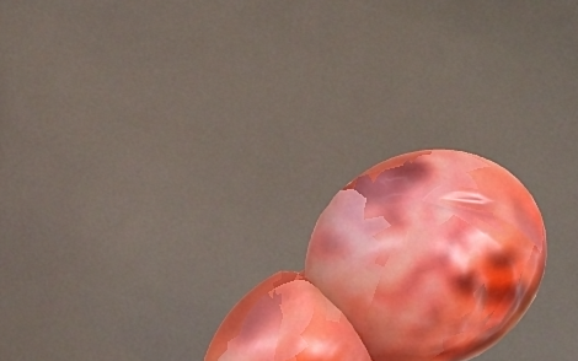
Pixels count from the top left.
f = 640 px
(1) How far into the scene is the meat skewer @ (410, 270), counting from the camera? Use inches. Answer in JSON.
Solution: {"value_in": 3.7}
(2) Along the viewing direction, how far away is pixel (47, 77)? Use inches. Answer in JSON.
Solution: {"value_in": 15.2}
(3) Say the depth of pixel (252, 125). Use inches. Answer in JSON.
Solution: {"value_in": 15.9}
(4) What's the range from the camera to pixel (135, 225)? Use inches. Answer in JSON.
Solution: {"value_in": 14.0}
(5) Find out if pixel (187, 90) is farther than 30 in from the camera
Answer in JSON.
Solution: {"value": false}
(6) Using depth, how far is pixel (252, 125) from the meat skewer @ (410, 270)? Use inches. Answer in JSON.
Solution: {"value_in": 12.4}
(7) Camera distance of pixel (550, 108)? Use inches. Answer in JSON.
Solution: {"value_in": 18.2}
